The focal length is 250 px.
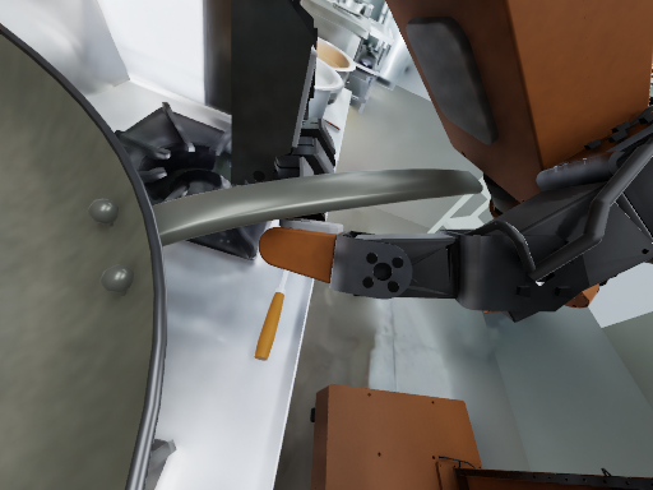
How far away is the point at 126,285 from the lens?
67mm

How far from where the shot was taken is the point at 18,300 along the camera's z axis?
7.5 centimetres

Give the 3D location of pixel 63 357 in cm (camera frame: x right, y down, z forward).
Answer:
(-7.1, 3.0, 6.8)

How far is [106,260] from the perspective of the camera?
0.250 ft

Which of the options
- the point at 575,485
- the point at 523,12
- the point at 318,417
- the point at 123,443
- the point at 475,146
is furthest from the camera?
the point at 318,417

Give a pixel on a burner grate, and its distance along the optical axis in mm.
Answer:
(153,126), 603 mm

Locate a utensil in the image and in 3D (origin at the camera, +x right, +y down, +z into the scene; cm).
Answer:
(260, 354), at (-9.5, 15.7, 36.5)

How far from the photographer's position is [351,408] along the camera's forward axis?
91.4 cm

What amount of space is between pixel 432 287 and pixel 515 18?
8.2 centimetres

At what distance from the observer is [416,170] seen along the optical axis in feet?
0.48

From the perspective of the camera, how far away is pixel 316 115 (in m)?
1.28

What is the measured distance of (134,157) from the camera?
20.84 inches

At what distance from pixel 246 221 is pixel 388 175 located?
0.08 m

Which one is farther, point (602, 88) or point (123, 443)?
point (602, 88)

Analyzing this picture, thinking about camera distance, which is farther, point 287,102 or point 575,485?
point 575,485

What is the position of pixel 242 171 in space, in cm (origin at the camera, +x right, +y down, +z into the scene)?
(-3.4, -3.0, 10.3)

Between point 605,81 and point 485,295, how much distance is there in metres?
0.08

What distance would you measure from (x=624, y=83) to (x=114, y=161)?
0.551 ft

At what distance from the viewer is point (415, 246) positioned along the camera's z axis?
0.09 m
